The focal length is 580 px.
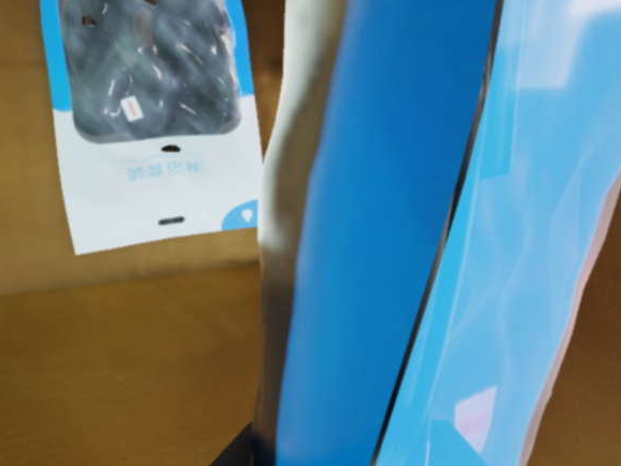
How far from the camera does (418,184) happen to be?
1.63 inches

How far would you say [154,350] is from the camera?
464mm

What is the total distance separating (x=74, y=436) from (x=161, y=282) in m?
0.194

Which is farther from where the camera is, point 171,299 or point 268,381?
point 171,299

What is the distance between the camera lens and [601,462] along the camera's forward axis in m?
0.284

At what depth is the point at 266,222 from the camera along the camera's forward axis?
0.075m

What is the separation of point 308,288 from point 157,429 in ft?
1.213

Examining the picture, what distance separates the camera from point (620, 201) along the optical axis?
261 millimetres

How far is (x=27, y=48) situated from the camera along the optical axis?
0.454m

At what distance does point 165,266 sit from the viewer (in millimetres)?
564

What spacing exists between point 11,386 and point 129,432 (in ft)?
0.344

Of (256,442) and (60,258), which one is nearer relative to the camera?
(256,442)

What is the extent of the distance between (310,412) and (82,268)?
20.71 inches

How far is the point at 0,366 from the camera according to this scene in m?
0.441

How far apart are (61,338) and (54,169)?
0.143 m

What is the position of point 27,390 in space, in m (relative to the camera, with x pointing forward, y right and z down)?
(0.419, -0.204, 0.113)

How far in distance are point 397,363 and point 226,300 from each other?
1.630 ft

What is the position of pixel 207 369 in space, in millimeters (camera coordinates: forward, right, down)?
(445, -79, 105)

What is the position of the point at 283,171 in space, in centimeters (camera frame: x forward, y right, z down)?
(6.5, -0.3, -0.7)

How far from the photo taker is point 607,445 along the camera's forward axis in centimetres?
27.9

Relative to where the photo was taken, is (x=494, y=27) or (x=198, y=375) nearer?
(x=494, y=27)

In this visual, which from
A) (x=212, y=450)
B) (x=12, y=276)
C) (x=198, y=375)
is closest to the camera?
(x=212, y=450)

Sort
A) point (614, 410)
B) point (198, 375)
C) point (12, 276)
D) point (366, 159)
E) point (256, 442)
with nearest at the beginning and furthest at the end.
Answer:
point (366, 159), point (256, 442), point (614, 410), point (198, 375), point (12, 276)
